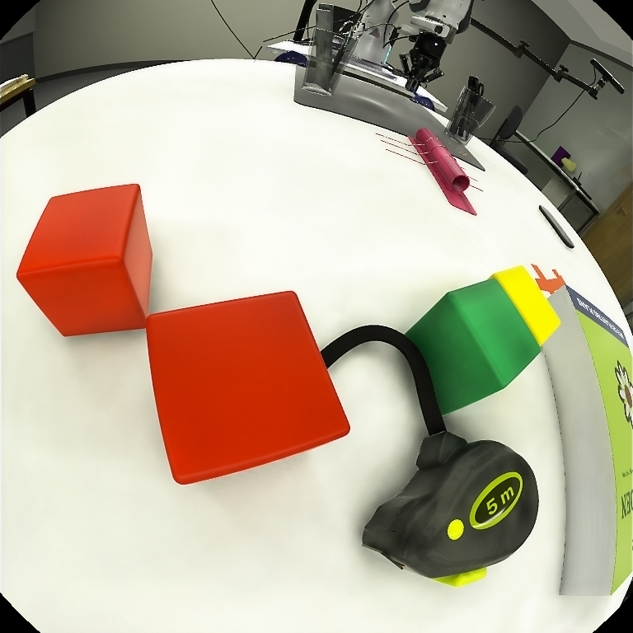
Q1. depth of point (461, 223) relative to the yellow cube seen at (532, 308), how much more
Roughly is fine.
A1. About 5 inches further away.

Q2. how far is the green cube seen at (500, 346) from the red cube seen at (81, 233) in real life
Roughly is fine.
A2. My estimate is 7 inches.

Q3. Seen from the camera, which is farther off, the mat seen at (385, 116) or the red cube seen at (81, 233)?
A3. the mat

Q4. How far does point (49, 243) lie from the point of view of this shot? Roughly is fine.
A4. About 3 inches from the camera.

Q5. what is distance of the green cube seen at (500, 346) to the camera
Roughly is fine.
A5. Looks like 4 inches.

